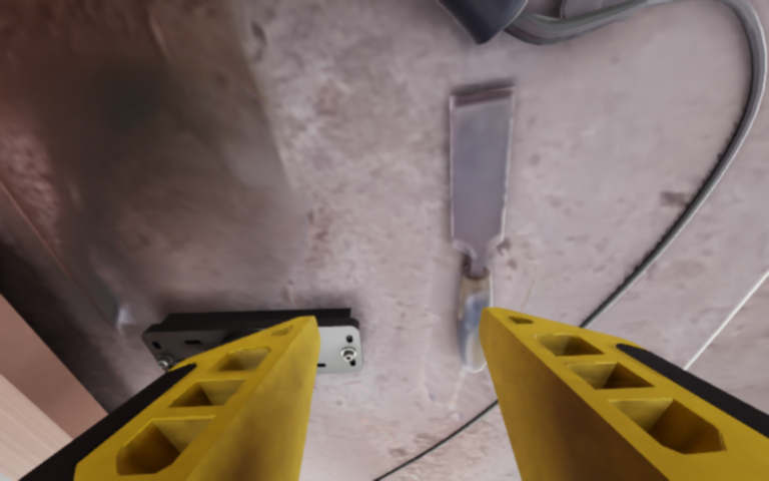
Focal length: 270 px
Input: Please report the distance between the lens and the grey drill cord located at (750,18). No need to be exact.
Output: 15 centimeters
Input: can u tell if the grey drill cord located at (750,18) is left or right of gripper
Output: right
Input: From the tips of the fingers, how far forward along the approach axis is the wide chisel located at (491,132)? No need to be exact.
Output: 12 centimeters
Input: Check whether the wide chisel lies right of the TCP. Return a boolean.
Output: true
Input: What is the depth gap between the gripper fingertips and the spot at pixel (191,173), along the approach direction only? No need to be exact.
Output: 13 centimeters
Input: Looking at this frame, how far are the fingertips from the spot at pixel (391,271)? No need to be exact.
Output: 15 centimeters
Input: Give the distance from the end effector fingertips to the spot at pixel (447,268). No need to be exact.
Output: 16 centimeters
Input: Shift needed to aim at the spot at pixel (191,173), excluding any forward motion? No need to be exact.
Output: left by 15 centimeters, up by 2 centimeters
